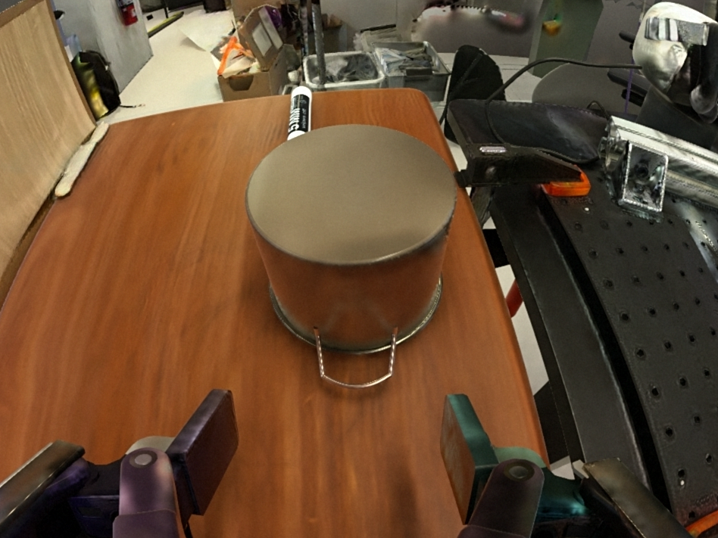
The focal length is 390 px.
Along the camera's viewing axis, how much farther is the point at (195,371) than the point at (241,536) in cm? 5
Along the camera's viewing axis, how much farther is the point at (185,228) than the silver metal pot @ (352,238) in cm? 10
Along the camera's viewing axis, how much farther is the point at (601,176) than the point at (234,244) in cm? 5
